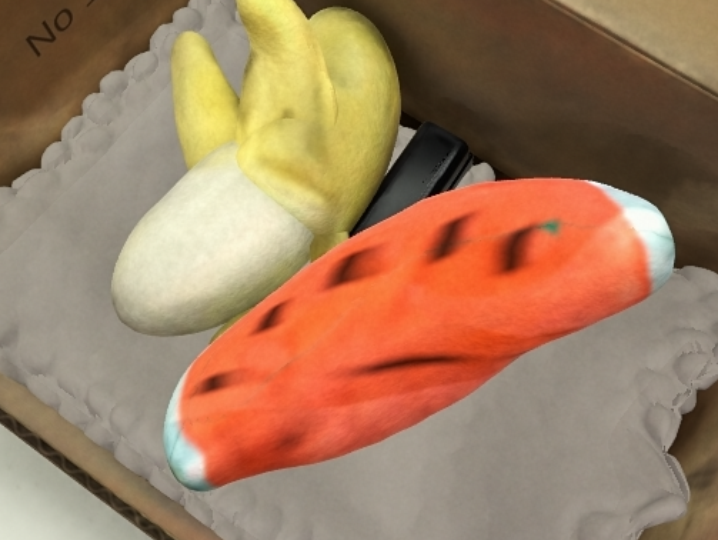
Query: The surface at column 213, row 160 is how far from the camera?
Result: 241 millimeters
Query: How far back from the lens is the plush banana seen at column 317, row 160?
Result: 231 millimeters
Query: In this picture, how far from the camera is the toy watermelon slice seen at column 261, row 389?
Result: 197 millimeters
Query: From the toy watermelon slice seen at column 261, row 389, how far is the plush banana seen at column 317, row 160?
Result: 70 millimeters
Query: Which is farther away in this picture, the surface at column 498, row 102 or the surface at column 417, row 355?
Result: The surface at column 498, row 102
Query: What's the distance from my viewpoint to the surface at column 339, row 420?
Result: 204 millimeters
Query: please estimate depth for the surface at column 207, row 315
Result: 232 millimeters
